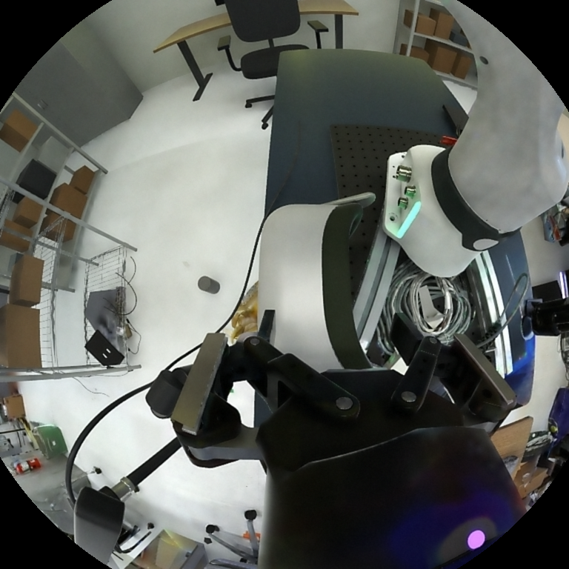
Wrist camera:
Point 312,251: how do the jaws need to move on all three axes to get there? 1.4 centimeters to the left, 3.9 centimeters up and 4.9 centimeters forward from the fingertips.
what move, relative to the hand itself, reaches point 450,143 Shift 16.0 centimeters to the right, 17.6 centimeters up and 8.8 centimeters forward.
Point 273,298 — left of the gripper or not? yep
Project the fingertip-to-point 273,298 vector onto the approach axis: how long is it? 3.1 centimeters along the approach axis.
